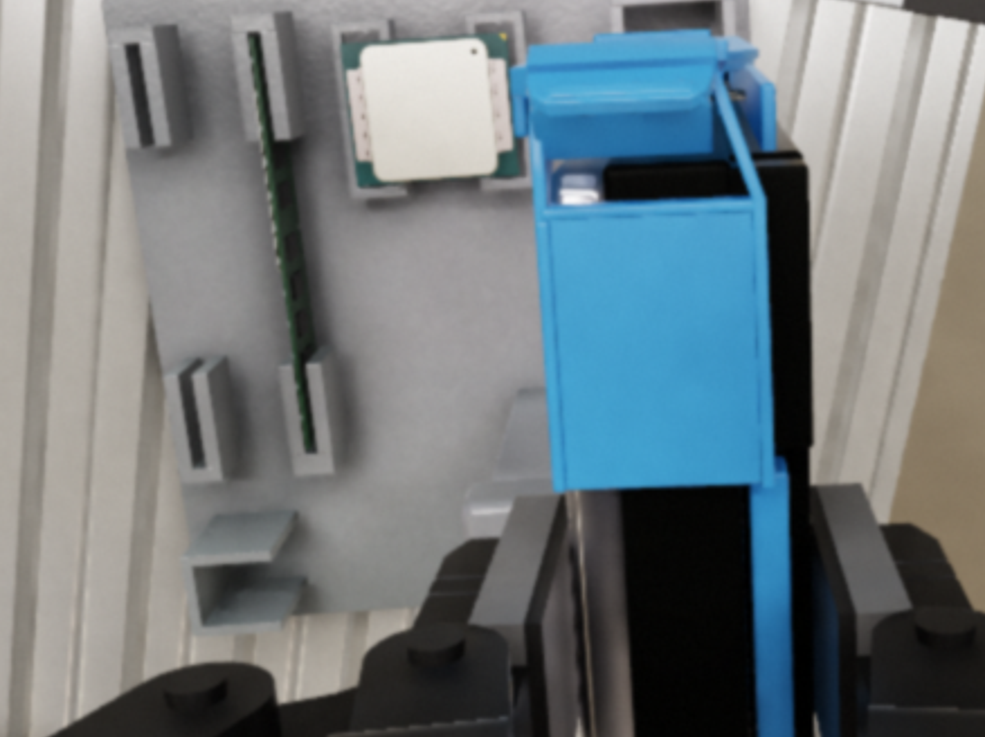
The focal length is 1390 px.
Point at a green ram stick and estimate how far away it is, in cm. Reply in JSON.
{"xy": [273, 160], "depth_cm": 43.8}
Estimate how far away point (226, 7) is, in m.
0.448
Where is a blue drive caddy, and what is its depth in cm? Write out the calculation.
Position in the image: (714, 239)
Edge pixels: (548, 441), (813, 413)
Apparent span = sqrt((813 - 548)**2 + (441 - 413)**2) = 266 px
True span ~ 2.5 cm
Distance = focal length * true span / apparent span = 1390 * 2.5 / 266 = 13.1 cm
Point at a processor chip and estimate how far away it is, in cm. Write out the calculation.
Position in the image: (441, 117)
Edge pixels: (424, 38), (434, 179)
Apparent span = sqrt((434 - 424)**2 + (179 - 38)**2) = 141 px
True span ~ 4.4 cm
Distance = focal length * true span / apparent span = 1390 * 4.4 / 141 = 43.4 cm
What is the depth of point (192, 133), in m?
0.456
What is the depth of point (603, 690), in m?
0.138
